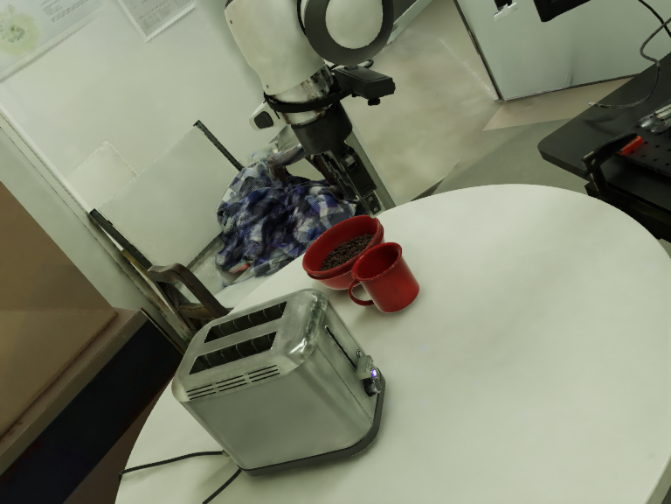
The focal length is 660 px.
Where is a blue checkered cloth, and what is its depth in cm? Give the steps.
Location: (247, 239)
Edge pixels: (224, 269), (297, 175)
Apparent span = sqrt((297 - 224)^2 + (269 - 175)^2) = 119 px
Physical span: about 37.5 cm
Depth = focal length * physical span / apparent span = 660 * 37.5 / 119 = 208.0 cm
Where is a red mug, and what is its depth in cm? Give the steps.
Location: (385, 278)
Edge pixels: (365, 252), (395, 312)
Apparent span = sqrt((395 - 365)^2 + (312 - 252)^2) = 67 px
Physical span: about 11.3 cm
Depth = focal length * physical span / apparent span = 660 * 11.3 / 67 = 111.3 cm
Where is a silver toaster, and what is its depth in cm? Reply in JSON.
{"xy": [254, 366], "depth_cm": 80.5}
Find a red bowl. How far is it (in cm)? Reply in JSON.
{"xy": [336, 239], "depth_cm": 127.8}
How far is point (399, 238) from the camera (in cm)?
125.3
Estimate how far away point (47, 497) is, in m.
1.427
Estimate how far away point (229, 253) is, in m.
2.070
